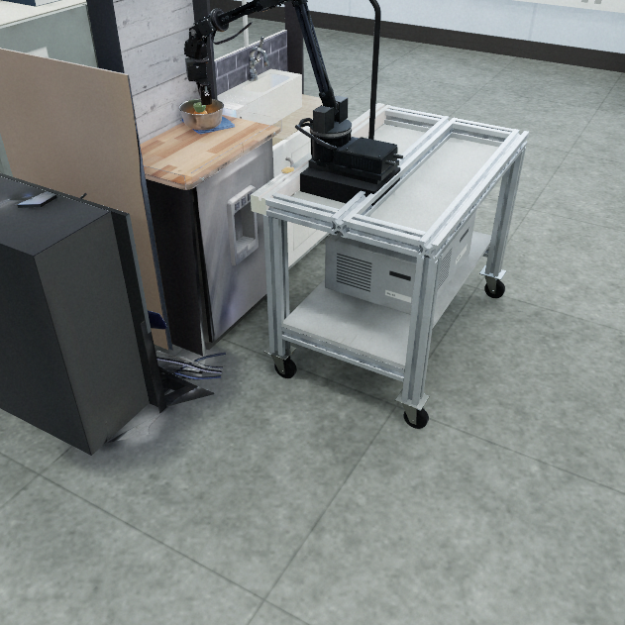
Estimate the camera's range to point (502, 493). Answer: 1.47 m
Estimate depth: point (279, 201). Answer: 1.46 m
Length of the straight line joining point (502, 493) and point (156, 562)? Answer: 0.74 m
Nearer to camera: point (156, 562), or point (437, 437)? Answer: point (156, 562)
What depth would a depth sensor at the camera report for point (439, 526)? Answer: 1.40 m
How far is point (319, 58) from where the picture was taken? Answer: 1.46 m
